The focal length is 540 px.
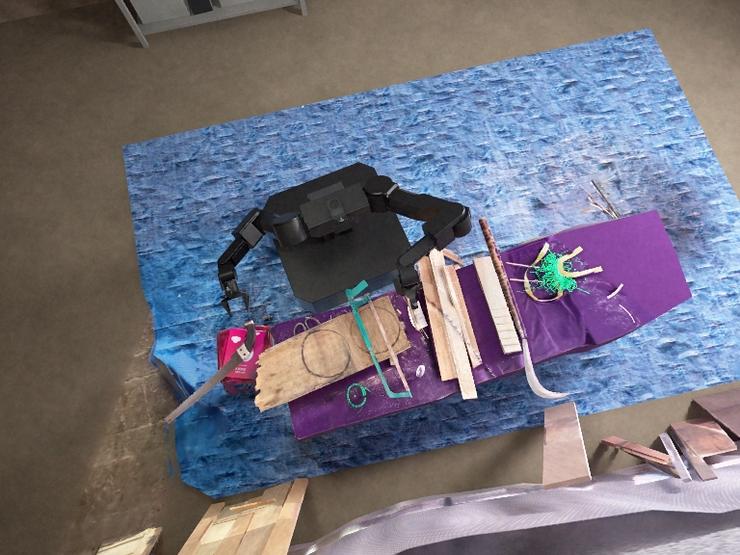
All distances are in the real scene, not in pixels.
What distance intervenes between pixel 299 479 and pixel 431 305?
1056mm

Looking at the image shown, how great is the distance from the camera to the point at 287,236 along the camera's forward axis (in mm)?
2155

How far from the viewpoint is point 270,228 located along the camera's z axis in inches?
89.51

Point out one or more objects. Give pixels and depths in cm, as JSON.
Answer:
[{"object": "tangled green cord", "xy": [563, 279], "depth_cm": 219.5}, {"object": "brown wooden board", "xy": [332, 353], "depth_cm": 209.7}, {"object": "pale slat", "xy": [503, 315], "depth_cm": 214.5}, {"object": "long brown plank", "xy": [443, 360], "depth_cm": 212.7}]

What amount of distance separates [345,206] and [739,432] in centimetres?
180.2

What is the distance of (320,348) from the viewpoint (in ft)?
6.91

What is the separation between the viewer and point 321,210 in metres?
2.16

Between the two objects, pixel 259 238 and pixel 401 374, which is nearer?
pixel 401 374

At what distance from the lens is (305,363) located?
2.08m

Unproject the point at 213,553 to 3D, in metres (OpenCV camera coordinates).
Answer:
(-0.538, 0.948, 1.863)

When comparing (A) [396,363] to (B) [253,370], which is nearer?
(A) [396,363]

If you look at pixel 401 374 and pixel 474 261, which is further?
pixel 474 261

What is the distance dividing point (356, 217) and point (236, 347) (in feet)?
2.68

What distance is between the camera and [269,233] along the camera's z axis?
7.588 ft

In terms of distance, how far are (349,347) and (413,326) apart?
27.6 centimetres

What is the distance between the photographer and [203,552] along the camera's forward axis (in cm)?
190.1

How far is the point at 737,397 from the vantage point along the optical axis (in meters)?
2.48

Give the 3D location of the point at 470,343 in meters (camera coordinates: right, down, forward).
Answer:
(0.397, 0.260, 2.139)
